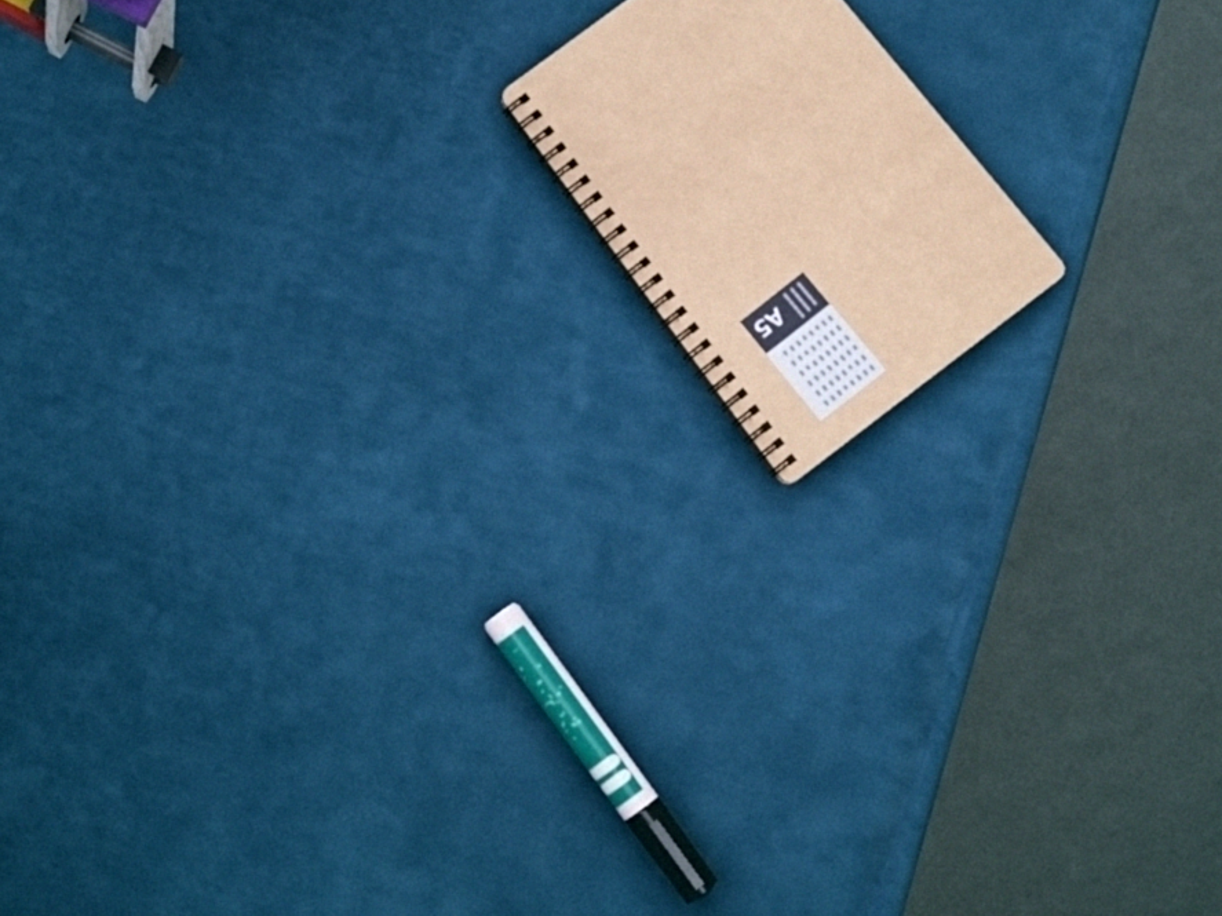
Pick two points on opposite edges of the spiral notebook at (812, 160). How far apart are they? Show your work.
True span ≈ 15.4 cm
Endpoints: (637, 294), (913, 84)
Span in pixels = √((913 - 637)² + (294 - 84)²) = 347 px
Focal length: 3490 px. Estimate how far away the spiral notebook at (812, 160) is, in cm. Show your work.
Depth = focal length × true span / span in pixels = 3490 × 15.4 / 347 = 154.9 cm
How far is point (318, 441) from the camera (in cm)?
148.5
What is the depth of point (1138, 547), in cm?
233.4
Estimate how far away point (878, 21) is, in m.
1.54
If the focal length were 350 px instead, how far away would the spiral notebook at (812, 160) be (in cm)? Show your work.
Depth = focal length × true span / span in pixels = 350 × 15.4 / 347 = 15.5 cm
